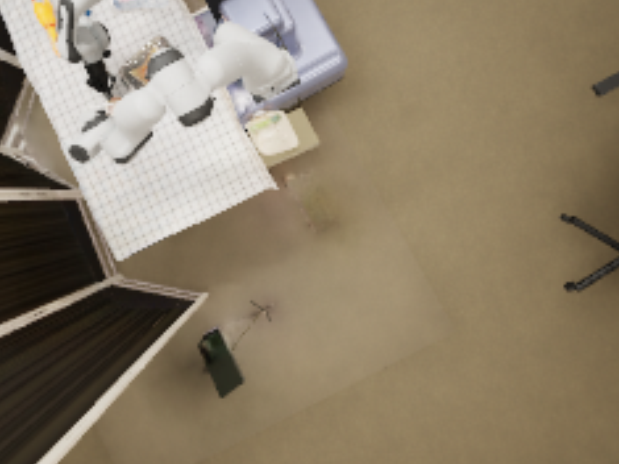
Now find how far the surface at column 222, row 341 is from the surface at column 267, row 180.
[A] 18 feet
[B] 8 feet
[C] 4 feet
[D] 2 feet
Answer: C
Can you tell how far the surface at column 241, row 193 is from the camera?
[A] 1 foot
[B] 5 feet
[C] 3 feet
[D] 11 feet
Answer: B
How far apart, point to point, are the surface at column 169, row 40 and the surface at column 241, row 193?
[A] 4 feet
[B] 1 foot
[C] 2 feet
[D] 7 feet
Answer: C
Based on this photo, what's the distance between the surface at column 138, row 117 and the surface at column 180, row 19?
[A] 5 feet
[B] 3 feet
[C] 8 feet
[D] 13 feet
Answer: B
Is the surface at column 180, row 19 less than 10 feet out from the lens?
[A] No
[B] Yes
Answer: B
How far is the surface at column 159, row 96 from where the picture was taken?
[A] 5 feet
[B] 3 feet
Answer: B
Can you see whether the surface at column 222, row 341 or the surface at column 169, row 40 is farther from the camera?
[A] the surface at column 169, row 40
[B] the surface at column 222, row 341
Answer: B
Of the surface at column 138, row 117 and the surface at column 267, row 180, which sits deeper in the scene?
[A] the surface at column 267, row 180
[B] the surface at column 138, row 117
Answer: A
